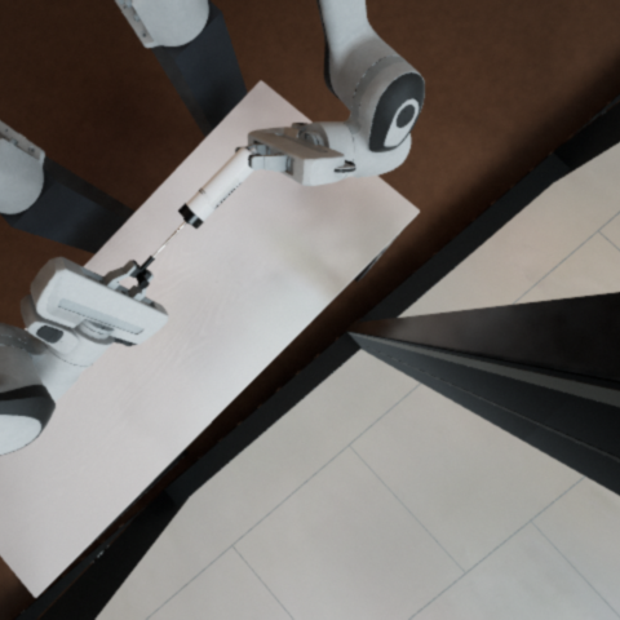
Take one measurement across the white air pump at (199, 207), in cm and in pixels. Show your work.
True span ≈ 25.9 cm
Edge pixels: (135, 278), (254, 148)
Apparent span = sqrt((254 - 135)^2 + (278 - 148)^2) = 176 px
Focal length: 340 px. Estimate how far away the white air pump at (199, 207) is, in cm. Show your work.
Depth = focal length * true span / apparent span = 340 * 25.9 / 176 = 50.0 cm
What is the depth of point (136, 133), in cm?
161.9
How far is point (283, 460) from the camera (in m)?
1.473
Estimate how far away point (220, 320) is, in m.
0.751
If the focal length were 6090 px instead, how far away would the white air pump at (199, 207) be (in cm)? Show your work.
Depth = focal length * true span / apparent span = 6090 * 25.9 / 176 = 896.2 cm
